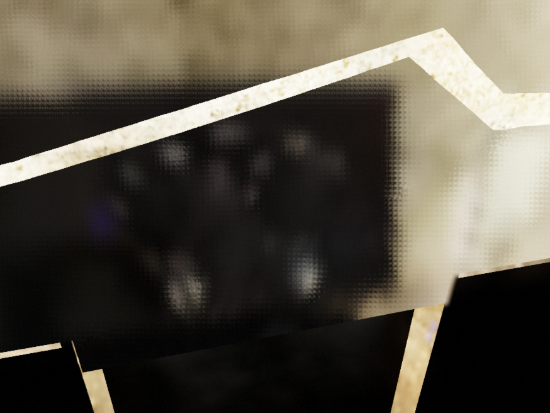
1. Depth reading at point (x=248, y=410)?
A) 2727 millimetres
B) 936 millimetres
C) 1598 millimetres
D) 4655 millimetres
B
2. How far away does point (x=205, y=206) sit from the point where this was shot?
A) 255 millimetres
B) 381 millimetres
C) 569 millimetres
C
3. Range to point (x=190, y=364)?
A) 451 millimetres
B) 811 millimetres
B
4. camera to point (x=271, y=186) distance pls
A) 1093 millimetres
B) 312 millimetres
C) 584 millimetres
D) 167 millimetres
C
